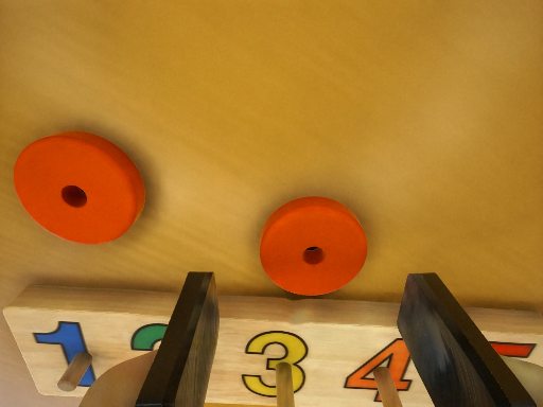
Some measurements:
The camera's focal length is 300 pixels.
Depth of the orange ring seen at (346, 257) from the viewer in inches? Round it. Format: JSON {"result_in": 4}
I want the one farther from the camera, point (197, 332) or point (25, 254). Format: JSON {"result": "point (25, 254)"}
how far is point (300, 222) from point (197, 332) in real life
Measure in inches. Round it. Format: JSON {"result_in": 2}
